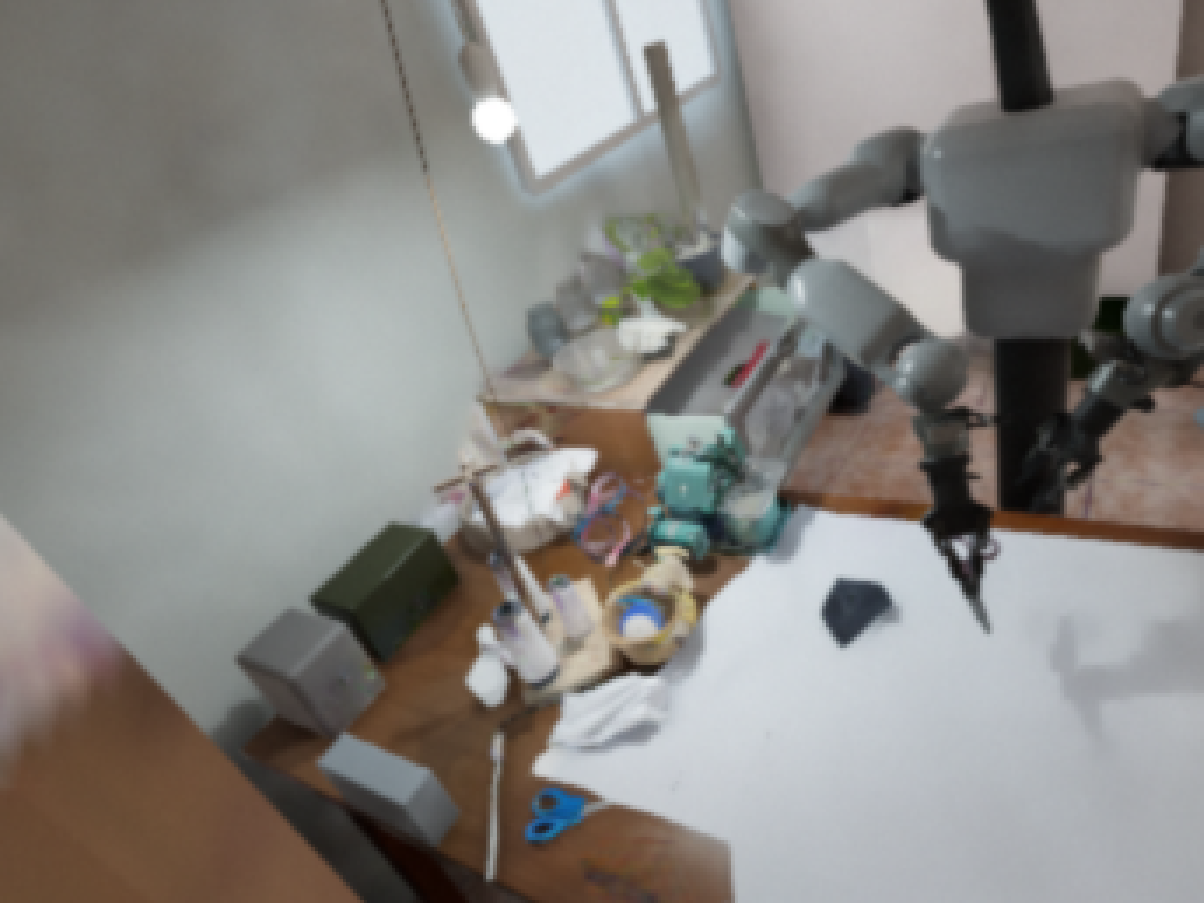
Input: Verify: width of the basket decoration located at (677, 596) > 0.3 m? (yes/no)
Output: no
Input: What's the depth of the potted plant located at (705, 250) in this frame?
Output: about 2.05 m
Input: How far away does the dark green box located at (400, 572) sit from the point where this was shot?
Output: about 1.48 m
